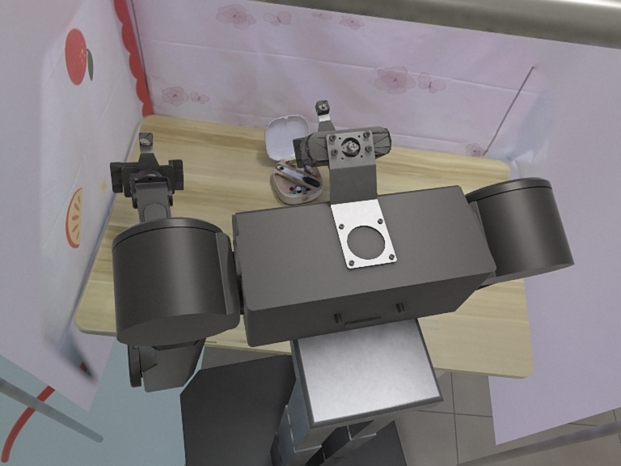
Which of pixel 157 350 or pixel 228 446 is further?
pixel 228 446

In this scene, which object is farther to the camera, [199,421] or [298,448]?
[199,421]

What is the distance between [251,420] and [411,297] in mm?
1070

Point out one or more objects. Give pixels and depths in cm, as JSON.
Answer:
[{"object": "sewing kit box", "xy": [279, 150], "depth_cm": 128.1}]

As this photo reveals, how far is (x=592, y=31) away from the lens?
21.2 centimetres

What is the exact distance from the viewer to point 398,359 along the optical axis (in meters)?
0.587

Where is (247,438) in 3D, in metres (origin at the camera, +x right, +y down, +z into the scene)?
(-0.177, 0.582, 1.434)

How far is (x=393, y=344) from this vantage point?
1.953 ft

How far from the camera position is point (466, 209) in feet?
1.832

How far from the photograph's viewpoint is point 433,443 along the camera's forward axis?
1.726m

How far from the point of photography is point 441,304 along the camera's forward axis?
58.6cm

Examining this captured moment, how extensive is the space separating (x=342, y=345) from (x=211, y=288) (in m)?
0.178

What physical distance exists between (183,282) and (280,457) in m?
0.755

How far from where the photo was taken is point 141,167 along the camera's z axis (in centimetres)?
103.3

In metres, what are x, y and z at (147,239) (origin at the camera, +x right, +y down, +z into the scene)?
(-0.160, 0.007, 0.499)

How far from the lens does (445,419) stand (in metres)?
1.770

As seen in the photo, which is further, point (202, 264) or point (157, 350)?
point (157, 350)
